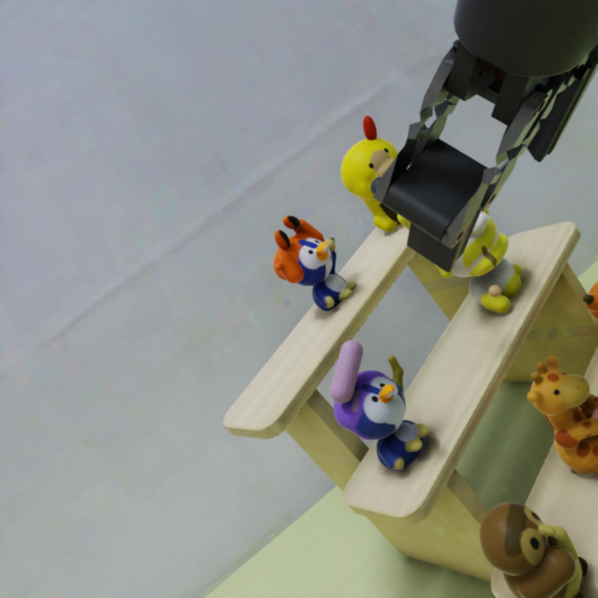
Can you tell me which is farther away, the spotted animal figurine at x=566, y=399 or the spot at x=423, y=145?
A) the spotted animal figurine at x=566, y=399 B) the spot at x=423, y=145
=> A)
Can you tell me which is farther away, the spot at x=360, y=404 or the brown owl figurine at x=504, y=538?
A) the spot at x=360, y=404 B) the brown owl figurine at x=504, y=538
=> A)
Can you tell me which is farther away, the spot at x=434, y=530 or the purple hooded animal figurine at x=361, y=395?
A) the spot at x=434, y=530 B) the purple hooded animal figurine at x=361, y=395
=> A)
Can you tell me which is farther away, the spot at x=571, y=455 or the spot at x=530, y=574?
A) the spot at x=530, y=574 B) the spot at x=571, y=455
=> B)
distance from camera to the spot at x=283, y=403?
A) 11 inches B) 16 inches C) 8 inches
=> A)
